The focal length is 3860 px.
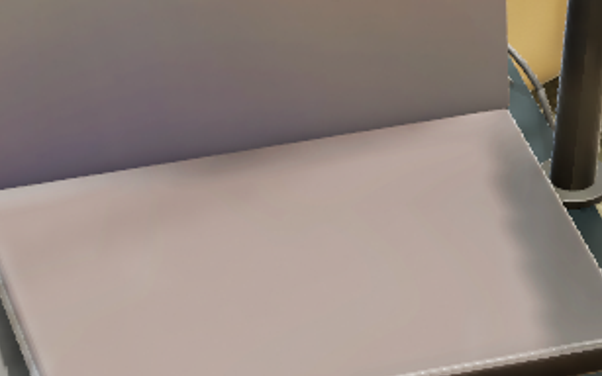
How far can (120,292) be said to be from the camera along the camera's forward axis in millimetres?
2604

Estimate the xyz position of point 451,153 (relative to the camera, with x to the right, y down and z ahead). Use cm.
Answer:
(10.7, -2.4, 273.9)

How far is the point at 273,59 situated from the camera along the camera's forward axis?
8.902 ft

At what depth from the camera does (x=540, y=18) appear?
404.1 centimetres

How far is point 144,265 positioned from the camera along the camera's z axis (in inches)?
103.47

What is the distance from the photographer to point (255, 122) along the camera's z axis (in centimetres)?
272.7

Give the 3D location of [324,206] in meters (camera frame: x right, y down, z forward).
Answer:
(0.016, 0.013, 2.686)

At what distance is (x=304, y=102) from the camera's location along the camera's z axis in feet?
8.97

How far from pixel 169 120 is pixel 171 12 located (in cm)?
8.0

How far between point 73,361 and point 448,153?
0.35 m

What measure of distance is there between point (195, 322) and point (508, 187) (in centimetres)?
26.8

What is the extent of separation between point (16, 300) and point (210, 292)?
13.1 centimetres

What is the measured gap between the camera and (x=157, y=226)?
266.2cm

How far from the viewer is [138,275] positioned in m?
2.62

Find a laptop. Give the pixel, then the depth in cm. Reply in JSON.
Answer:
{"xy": [297, 42], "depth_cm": 271.4}
